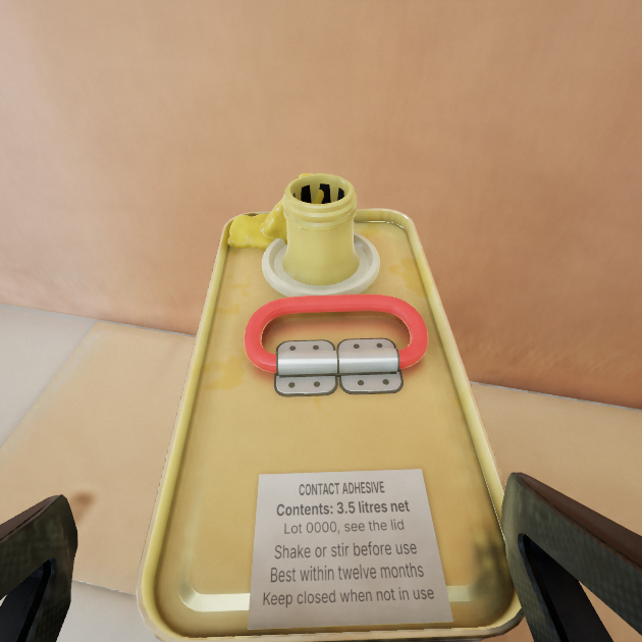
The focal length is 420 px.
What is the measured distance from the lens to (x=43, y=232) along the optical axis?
0.427 meters

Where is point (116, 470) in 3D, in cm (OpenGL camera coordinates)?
(-18.1, -13.2, -36.9)

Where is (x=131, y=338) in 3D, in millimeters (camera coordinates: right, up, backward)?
(-218, -21, -482)

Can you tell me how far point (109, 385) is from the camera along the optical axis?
0.435 meters

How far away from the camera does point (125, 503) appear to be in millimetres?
349

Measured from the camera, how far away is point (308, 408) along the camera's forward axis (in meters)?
0.128

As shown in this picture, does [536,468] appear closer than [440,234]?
No

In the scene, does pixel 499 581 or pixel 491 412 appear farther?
pixel 491 412

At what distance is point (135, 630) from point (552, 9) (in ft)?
1.518

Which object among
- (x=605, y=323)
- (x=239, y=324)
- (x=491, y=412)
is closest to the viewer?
(x=239, y=324)

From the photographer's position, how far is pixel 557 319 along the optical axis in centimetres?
36.0

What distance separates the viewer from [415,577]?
0.313 ft

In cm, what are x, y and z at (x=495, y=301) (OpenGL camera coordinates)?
(15.1, 1.7, -36.1)

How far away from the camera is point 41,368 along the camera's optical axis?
460mm

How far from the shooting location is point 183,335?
1.613ft

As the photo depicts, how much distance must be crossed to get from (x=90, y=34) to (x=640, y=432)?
552mm

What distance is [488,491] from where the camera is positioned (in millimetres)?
110

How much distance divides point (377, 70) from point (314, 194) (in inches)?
5.66

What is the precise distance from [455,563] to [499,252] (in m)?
0.277

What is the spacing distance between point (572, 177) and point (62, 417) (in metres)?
0.478

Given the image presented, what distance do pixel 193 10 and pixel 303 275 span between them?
8.25 inches

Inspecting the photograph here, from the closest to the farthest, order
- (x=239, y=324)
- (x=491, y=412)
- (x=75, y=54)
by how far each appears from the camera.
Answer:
1. (x=239, y=324)
2. (x=75, y=54)
3. (x=491, y=412)

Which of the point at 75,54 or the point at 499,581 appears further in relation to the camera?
the point at 75,54
